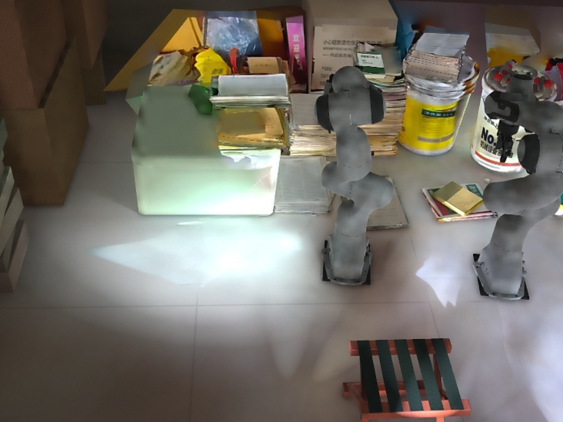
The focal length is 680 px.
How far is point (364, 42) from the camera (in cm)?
297.5
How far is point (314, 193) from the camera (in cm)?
279.6
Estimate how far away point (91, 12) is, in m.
3.032
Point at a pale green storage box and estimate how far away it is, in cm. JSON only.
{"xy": [186, 157], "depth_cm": 240.9}
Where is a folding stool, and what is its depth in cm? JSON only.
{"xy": [450, 397], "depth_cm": 180.2}
